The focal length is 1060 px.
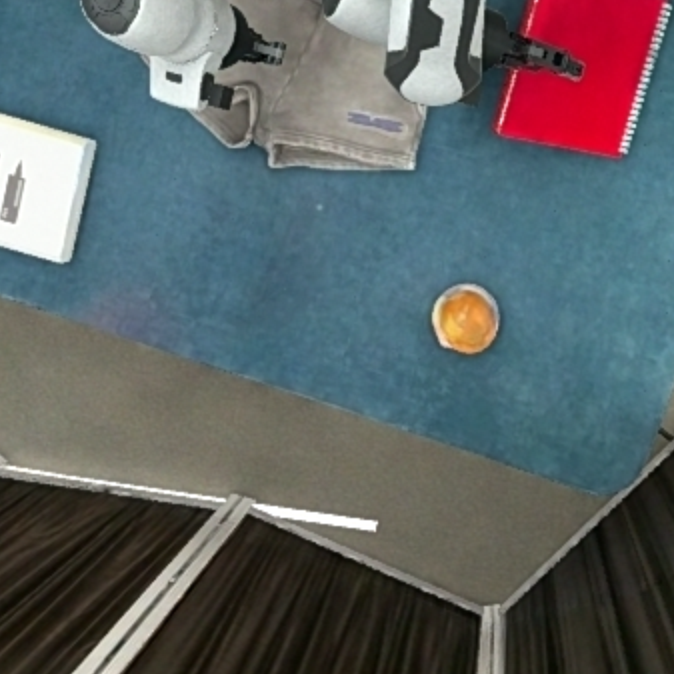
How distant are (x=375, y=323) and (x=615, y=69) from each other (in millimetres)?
458

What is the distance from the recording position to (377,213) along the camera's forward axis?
4.750ft

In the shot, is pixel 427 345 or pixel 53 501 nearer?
pixel 427 345

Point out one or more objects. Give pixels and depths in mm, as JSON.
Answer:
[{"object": "red spiral notebook", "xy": [623, 31], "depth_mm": 1344}, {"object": "orange brown bun", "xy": [459, 329], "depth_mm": 1403}, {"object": "white box", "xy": [17, 203], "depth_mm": 1474}]

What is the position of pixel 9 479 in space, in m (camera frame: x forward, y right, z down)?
(2.273, -0.697, 0.302)

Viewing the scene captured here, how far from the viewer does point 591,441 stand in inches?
56.98

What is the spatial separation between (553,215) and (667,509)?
73.5 centimetres

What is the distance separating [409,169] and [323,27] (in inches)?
8.67

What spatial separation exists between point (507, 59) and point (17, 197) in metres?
0.692

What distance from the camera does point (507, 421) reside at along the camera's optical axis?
57.52 inches

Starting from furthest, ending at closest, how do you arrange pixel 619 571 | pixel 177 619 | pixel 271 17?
pixel 619 571 → pixel 177 619 → pixel 271 17

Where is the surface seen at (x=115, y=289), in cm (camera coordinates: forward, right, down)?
(152.0, -31.6, -6.8)

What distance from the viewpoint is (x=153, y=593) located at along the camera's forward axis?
175.4 centimetres

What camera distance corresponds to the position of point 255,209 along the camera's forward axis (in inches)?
57.98

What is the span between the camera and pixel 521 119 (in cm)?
135.0

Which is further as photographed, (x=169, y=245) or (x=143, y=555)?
(x=143, y=555)

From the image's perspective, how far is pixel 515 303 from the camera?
143.7 centimetres

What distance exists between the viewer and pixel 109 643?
5.127ft
